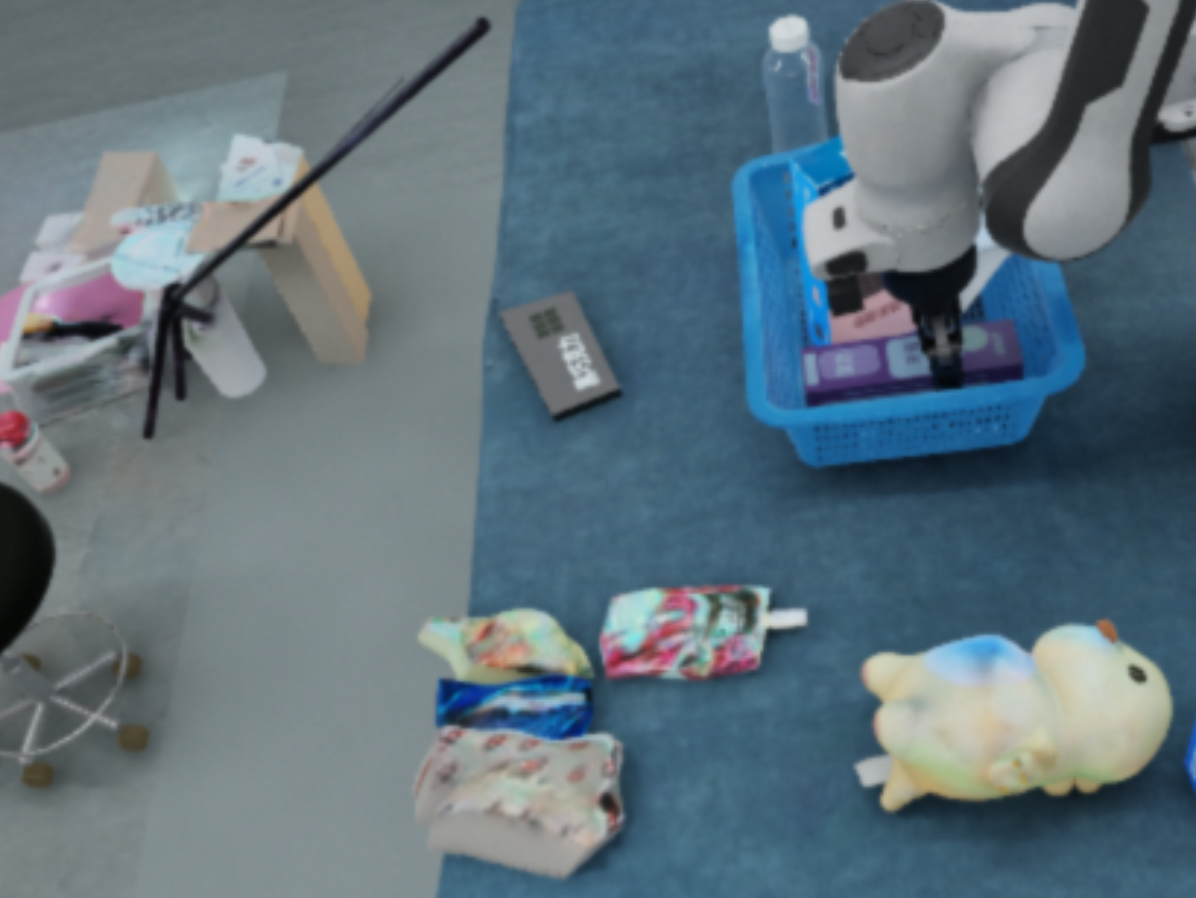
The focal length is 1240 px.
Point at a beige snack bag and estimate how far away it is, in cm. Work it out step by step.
Location: (483, 805)
Endpoints: (415, 797), (622, 809)
Apparent size = √((622 - 415)² + (809 - 797)²) = 207 px
Physical size ≈ 16.7 cm
Depth = focal length · physical size / apparent size = 1240 · 16.7 / 207 = 100.0 cm
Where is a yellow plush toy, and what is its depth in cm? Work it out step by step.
Location: (1086, 718)
Endpoints: (874, 733), (1169, 697)
Apparent size = √((1169 - 874)² + (733 - 697)²) = 297 px
Physical size ≈ 19.8 cm
Depth = focal length · physical size / apparent size = 1240 · 19.8 / 297 = 82.7 cm
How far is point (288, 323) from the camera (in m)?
2.534
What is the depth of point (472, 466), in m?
2.208
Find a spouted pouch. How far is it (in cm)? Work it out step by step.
Location: (644, 639)
Endpoints: (599, 638), (765, 630)
Apparent size = √((765 - 599)² + (638 - 630)²) = 166 px
Physical size ≈ 13.8 cm
Depth = focal length · physical size / apparent size = 1240 · 13.8 / 166 = 103.1 cm
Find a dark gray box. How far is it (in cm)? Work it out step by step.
Location: (586, 381)
Endpoints: (527, 371), (595, 337)
Apparent size = √((595 - 527)² + (371 - 337)²) = 76 px
Physical size ≈ 7.6 cm
Depth = focal length · physical size / apparent size = 1240 · 7.6 / 76 = 124.0 cm
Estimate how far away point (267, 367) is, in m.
2.469
